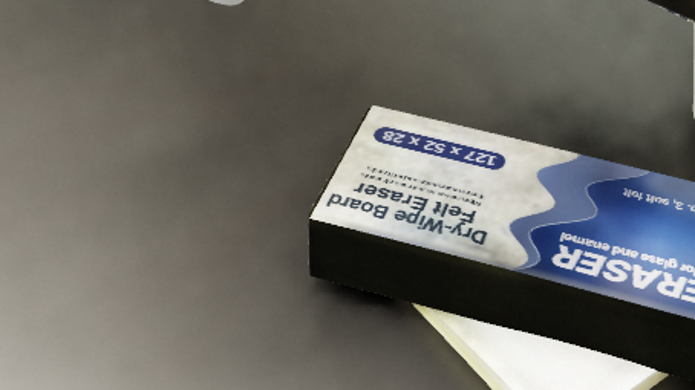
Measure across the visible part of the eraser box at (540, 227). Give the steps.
Real span: about 5.7 cm
Edge pixels: (513, 330), (562, 149)
Span in the image = sqrt((562 - 513)^2 + (330 - 149)^2) = 188 px
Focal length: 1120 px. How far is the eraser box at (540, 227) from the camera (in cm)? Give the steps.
Depth = focal length * real span / span in the image = 1120 * 5.7 / 188 = 34.0 cm
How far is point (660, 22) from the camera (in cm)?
45.9
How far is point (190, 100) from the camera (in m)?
0.408
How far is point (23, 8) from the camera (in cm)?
44.3
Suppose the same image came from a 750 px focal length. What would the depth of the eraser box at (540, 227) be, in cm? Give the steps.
Depth = focal length * real span / span in the image = 750 * 5.7 / 188 = 22.7 cm
